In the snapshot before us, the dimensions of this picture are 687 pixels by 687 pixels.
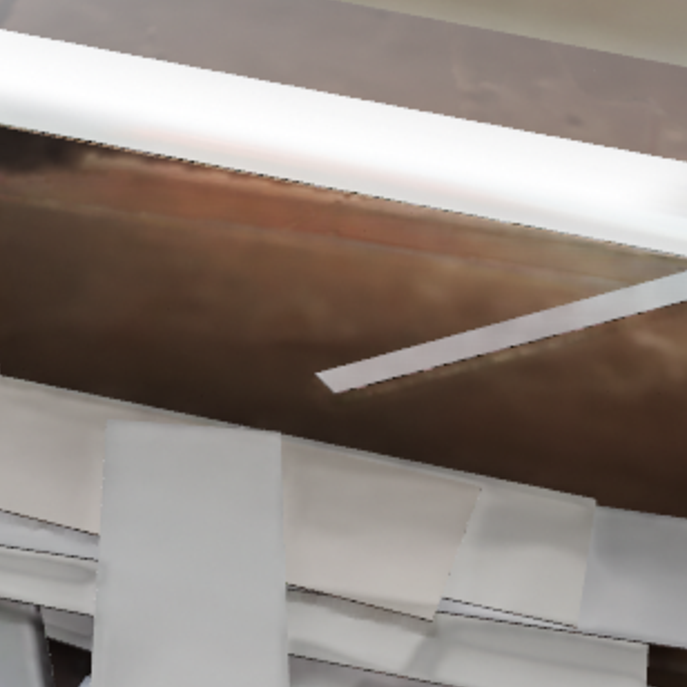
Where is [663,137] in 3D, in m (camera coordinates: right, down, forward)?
(0.055, -0.036, 0.385)

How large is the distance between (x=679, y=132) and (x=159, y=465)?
0.138m

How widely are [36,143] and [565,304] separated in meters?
0.090

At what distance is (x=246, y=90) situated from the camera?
14.93 inches

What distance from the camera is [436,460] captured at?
307mm

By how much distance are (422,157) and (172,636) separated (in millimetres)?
122

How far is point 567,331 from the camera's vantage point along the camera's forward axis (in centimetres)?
33.2

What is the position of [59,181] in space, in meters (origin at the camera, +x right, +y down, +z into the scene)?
(-0.045, -0.026, 0.351)

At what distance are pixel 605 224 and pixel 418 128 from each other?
47mm

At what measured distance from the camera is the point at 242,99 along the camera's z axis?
1.231 ft

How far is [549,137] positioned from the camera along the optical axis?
0.380m

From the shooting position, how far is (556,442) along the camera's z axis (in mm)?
313

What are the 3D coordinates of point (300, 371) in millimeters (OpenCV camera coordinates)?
(-6, 4, 319)

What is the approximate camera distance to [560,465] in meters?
0.309

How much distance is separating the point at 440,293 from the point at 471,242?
1.6 centimetres

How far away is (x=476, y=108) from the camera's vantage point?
0.385 m

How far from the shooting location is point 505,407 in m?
0.318
